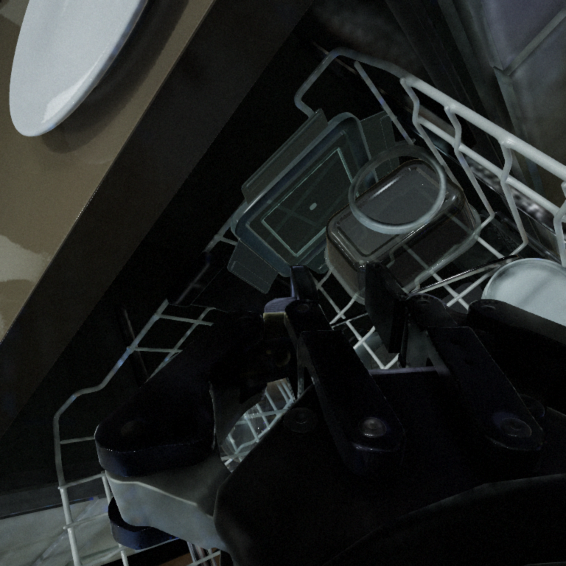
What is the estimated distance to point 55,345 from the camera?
267 millimetres

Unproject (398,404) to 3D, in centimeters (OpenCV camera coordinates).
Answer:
(2.6, 2.7, 8.9)

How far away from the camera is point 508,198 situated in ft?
0.903

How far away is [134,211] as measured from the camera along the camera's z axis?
8.75 inches

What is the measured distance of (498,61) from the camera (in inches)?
11.58

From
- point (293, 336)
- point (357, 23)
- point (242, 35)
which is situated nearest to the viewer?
point (293, 336)

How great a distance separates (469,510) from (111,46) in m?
0.208

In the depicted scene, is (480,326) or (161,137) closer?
(480,326)

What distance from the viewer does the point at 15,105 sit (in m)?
0.260

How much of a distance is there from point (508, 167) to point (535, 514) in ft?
0.818

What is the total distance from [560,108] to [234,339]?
0.404 m

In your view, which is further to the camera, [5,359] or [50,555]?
[50,555]

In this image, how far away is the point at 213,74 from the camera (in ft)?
0.620

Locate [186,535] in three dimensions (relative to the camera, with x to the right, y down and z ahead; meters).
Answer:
(-0.019, 0.049, 0.078)

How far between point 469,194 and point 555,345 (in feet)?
2.465

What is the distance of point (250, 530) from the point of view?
0.063m

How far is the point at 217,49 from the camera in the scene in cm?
18.2
